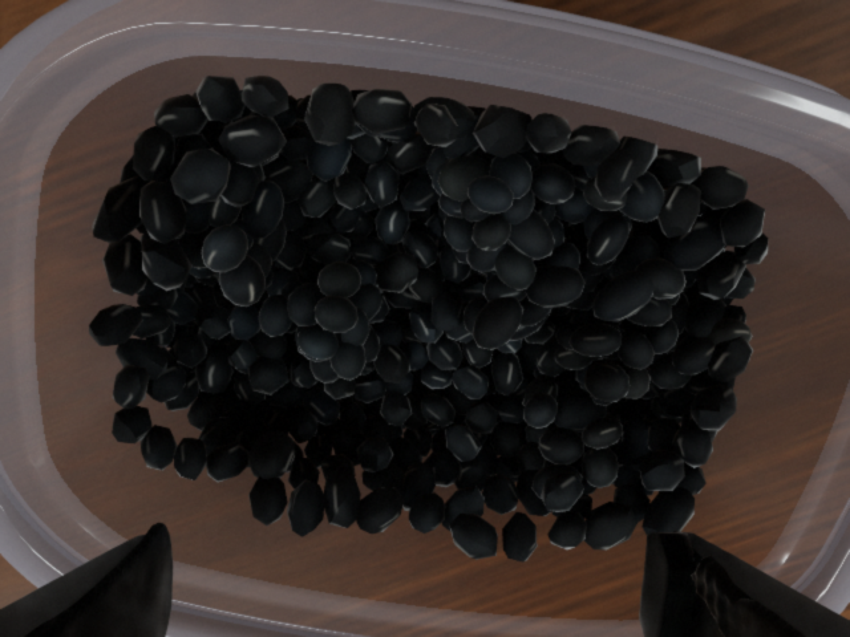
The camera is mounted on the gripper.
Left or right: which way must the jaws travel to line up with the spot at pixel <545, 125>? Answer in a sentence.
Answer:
Relative to the end effector, the spot at pixel <545, 125> falls on the right.
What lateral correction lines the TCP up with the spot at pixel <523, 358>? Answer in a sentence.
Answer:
The sideways correction needed to align the end effector with the spot at pixel <523, 358> is 28 millimeters right.
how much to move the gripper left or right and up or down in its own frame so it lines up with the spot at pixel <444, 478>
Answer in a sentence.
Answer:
To center the spot at pixel <444, 478> on the tool axis, the gripper moves 8 millimeters right and 25 millimeters down.
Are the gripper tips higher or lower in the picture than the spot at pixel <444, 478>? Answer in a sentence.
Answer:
The gripper tips are lower in the picture.
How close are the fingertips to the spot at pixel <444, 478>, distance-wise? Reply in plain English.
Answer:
Distance from the fingertips to the spot at pixel <444, 478>: 64 millimeters.
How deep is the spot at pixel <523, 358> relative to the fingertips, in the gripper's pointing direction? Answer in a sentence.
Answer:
For the fingertips to be even with the spot at pixel <523, 358>, the arm must advance 75 millimeters.
